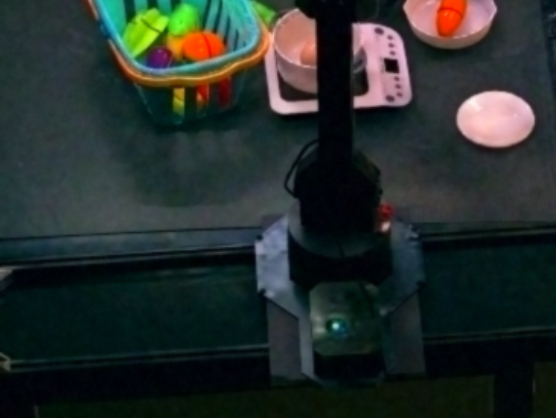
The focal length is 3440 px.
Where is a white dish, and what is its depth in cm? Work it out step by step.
Pixel: (485, 113)
Edge pixels: (456, 119), (534, 119)
Size in pixels = 534 - 456 = 78 px
Actual size: about 9.9 cm
Depth = focal length * actual size / size in pixels = 3440 * 9.9 / 78 = 436.6 cm
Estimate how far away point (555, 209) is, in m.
4.301
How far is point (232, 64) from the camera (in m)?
4.304
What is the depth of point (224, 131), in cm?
439.1
